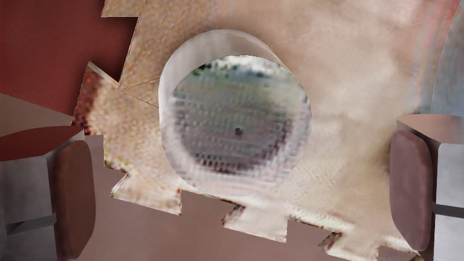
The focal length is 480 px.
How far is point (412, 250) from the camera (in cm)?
31.9
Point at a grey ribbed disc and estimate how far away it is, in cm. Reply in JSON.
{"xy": [231, 116], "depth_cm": 20.4}
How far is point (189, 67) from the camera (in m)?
0.200
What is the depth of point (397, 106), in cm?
27.2
